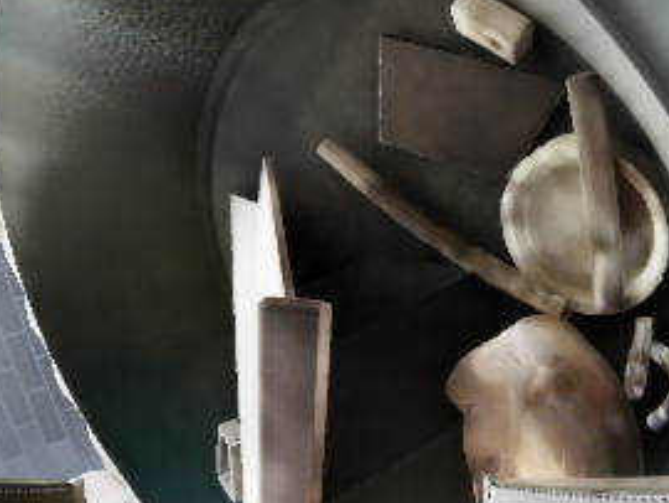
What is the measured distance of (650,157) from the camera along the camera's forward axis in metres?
0.147

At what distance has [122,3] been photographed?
0.196 m

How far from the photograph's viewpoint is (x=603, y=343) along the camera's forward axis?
7.06 inches

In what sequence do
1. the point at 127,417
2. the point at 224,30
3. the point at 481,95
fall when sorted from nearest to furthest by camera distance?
the point at 481,95 < the point at 224,30 < the point at 127,417

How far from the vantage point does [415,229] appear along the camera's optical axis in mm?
194

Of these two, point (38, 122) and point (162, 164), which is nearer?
point (38, 122)

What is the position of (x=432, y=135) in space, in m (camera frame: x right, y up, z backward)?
(0.028, 0.033, -0.186)

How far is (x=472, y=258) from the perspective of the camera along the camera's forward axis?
18.7 centimetres

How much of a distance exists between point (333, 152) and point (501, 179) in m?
0.055

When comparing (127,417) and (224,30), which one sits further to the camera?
(127,417)

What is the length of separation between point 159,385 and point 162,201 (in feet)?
0.286

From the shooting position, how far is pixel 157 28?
21.2 centimetres

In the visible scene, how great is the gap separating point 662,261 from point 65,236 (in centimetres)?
23.0

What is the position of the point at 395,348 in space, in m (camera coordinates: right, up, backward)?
(0.017, -0.027, -0.181)

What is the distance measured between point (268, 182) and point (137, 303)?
161 millimetres

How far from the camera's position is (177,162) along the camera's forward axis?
27.1 cm

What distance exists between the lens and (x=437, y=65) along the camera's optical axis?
175 millimetres
